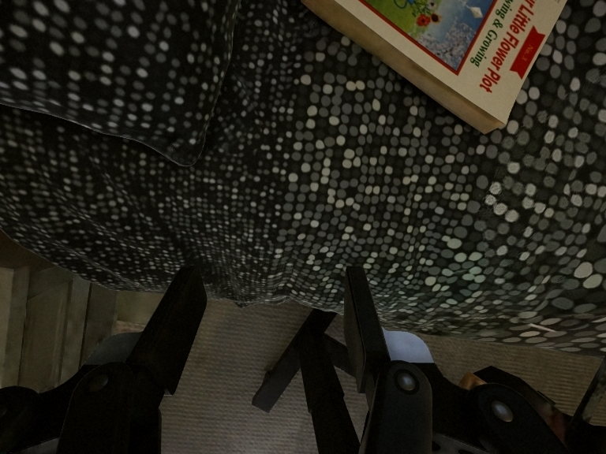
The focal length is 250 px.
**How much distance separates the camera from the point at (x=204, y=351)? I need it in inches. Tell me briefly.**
38.5 inches, roughly.

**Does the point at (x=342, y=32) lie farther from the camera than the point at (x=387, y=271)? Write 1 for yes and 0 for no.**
0

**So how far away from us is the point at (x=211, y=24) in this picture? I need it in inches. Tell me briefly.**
5.8 inches, roughly.

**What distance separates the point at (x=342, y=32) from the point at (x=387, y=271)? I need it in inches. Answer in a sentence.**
It comes to 9.0 inches.

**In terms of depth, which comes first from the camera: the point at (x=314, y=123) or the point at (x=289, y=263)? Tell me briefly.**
Looks like the point at (x=314, y=123).

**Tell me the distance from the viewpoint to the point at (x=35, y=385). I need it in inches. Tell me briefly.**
Depth: 13.0 inches.

